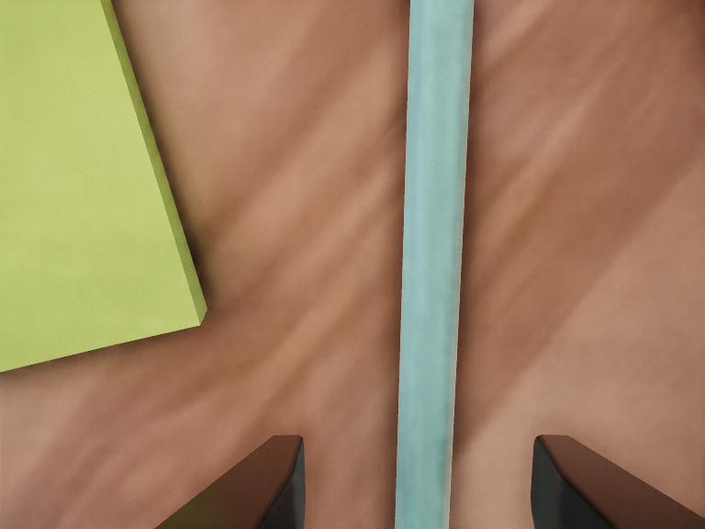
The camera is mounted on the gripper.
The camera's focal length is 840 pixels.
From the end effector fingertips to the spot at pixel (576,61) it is six centimetres.
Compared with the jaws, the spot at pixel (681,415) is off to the right.
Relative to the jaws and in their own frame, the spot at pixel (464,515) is one centimetre right, one centimetre down and one centimetre forward.
